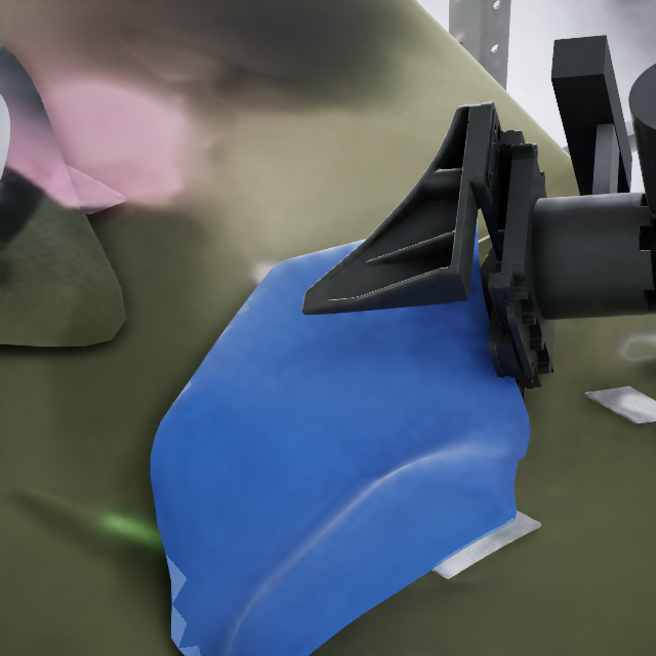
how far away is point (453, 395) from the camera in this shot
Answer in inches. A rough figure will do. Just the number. 35
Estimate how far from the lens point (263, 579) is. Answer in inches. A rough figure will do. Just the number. 33
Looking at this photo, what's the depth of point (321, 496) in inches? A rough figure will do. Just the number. 34
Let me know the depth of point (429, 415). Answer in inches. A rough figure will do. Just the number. 34
